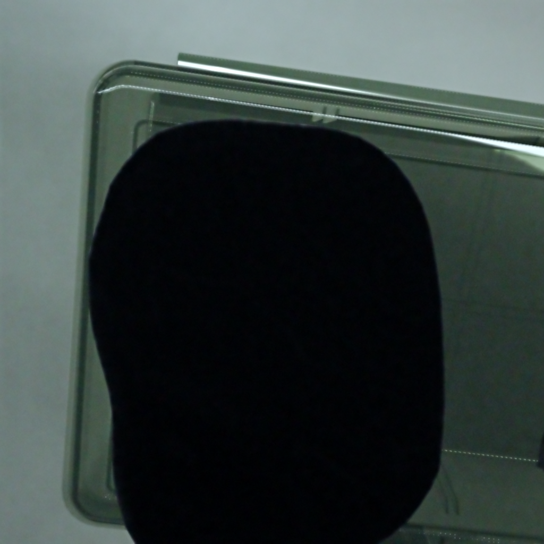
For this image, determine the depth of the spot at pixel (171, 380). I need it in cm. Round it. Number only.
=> 12
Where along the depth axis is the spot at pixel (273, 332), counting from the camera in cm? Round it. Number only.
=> 12
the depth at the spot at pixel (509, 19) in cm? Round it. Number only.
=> 18
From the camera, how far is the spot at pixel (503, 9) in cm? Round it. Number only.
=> 18
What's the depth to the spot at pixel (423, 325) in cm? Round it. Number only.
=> 12
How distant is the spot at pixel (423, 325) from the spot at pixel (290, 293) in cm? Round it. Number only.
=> 3
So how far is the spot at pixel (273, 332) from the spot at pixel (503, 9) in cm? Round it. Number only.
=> 12
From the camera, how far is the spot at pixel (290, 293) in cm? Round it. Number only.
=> 12
